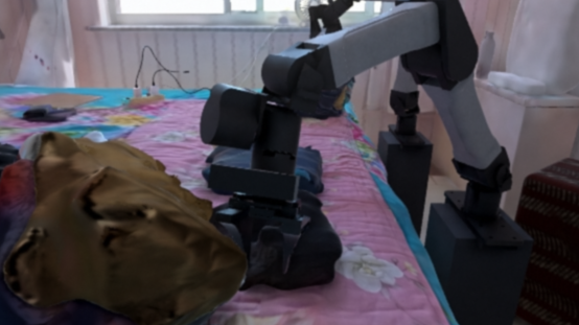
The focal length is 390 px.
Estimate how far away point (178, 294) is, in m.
0.39
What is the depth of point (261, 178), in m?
0.39
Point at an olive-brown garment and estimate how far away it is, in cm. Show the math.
Position in the image: (128, 237)
Endpoints: (34, 211), (245, 271)
Size in the image = sqrt((245 - 34)^2 + (271 - 211)^2) = 219 px
Actual size ≈ 22.1 cm
Distance from the camera = focal length * actual size / size in the image = 390 * 22.1 / 219 = 39.4 cm
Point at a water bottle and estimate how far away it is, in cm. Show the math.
Position in the image: (486, 46)
Endpoints: (481, 80), (491, 31)
Size in the image = sqrt((491 - 481)^2 + (80 - 31)^2) = 50 px
Actual size ≈ 22.7 cm
Distance from the camera = focal length * actual size / size in the image = 390 * 22.7 / 50 = 177.1 cm
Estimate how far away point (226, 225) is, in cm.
46.4
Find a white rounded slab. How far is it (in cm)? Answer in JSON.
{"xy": [559, 54], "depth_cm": 143.8}
